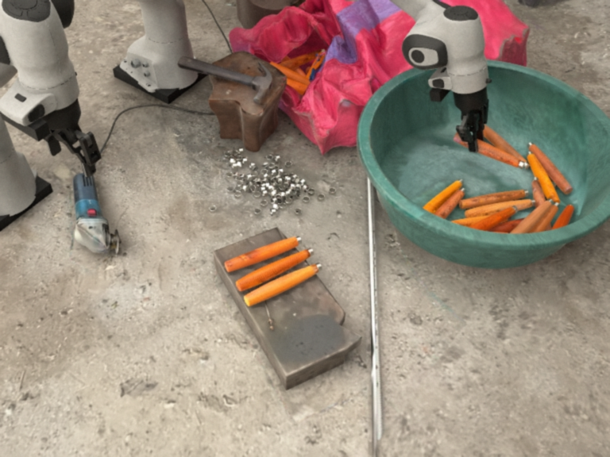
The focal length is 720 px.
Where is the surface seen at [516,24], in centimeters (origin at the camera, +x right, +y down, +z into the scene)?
(57.8, -55.6, 196.4)

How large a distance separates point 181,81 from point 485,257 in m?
0.948

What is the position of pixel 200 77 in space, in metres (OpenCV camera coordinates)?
(-0.293, -0.424, 2.015)

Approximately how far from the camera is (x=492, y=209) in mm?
1674

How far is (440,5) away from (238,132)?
1.916 ft

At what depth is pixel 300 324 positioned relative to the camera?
141.9cm

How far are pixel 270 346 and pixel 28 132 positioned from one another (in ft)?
1.913

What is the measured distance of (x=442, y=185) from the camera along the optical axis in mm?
1758

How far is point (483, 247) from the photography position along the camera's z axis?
1.506 metres

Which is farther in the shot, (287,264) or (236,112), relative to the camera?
(236,112)

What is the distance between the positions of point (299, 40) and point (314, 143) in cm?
32.7

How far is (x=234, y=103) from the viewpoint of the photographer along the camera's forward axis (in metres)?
1.745

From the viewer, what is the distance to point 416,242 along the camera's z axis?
5.308 feet

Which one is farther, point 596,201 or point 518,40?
point 518,40

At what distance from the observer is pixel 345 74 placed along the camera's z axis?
5.944 feet

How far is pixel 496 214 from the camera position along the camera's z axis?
5.380ft

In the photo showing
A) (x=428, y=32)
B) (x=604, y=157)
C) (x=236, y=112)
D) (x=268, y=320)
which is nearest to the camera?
(x=268, y=320)
